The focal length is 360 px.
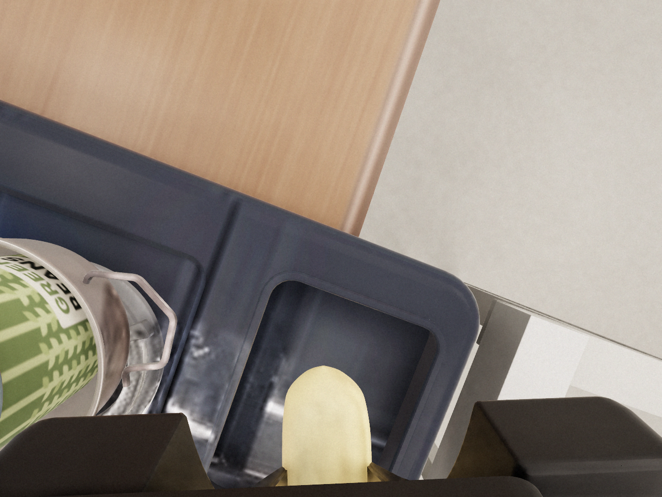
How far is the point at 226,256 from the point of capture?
15.8 cm

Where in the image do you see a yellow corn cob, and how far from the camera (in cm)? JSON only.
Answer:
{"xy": [337, 446], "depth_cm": 12.2}

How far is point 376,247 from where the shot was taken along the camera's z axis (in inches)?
6.53

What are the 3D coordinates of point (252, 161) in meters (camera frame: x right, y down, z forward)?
(-0.044, -0.049, 0.201)

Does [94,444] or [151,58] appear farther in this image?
[151,58]

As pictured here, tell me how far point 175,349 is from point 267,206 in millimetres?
77

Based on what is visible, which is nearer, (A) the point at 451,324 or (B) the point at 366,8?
(A) the point at 451,324

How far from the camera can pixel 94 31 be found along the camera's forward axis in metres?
0.191

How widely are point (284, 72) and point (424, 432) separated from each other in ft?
0.651

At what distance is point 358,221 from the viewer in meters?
0.207

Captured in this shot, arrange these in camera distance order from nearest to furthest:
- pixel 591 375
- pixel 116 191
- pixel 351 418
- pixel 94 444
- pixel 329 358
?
pixel 94 444, pixel 351 418, pixel 116 191, pixel 329 358, pixel 591 375

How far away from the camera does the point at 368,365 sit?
0.195m

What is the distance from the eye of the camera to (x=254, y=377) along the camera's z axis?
7.53 inches

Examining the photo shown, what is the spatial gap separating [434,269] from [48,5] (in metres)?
0.240

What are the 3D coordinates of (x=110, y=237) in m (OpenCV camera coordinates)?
(-0.097, -0.005, 0.158)

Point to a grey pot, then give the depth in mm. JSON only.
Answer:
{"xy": [79, 281], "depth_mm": 127}

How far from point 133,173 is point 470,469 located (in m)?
0.159

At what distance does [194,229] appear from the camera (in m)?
0.156

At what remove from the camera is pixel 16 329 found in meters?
0.106
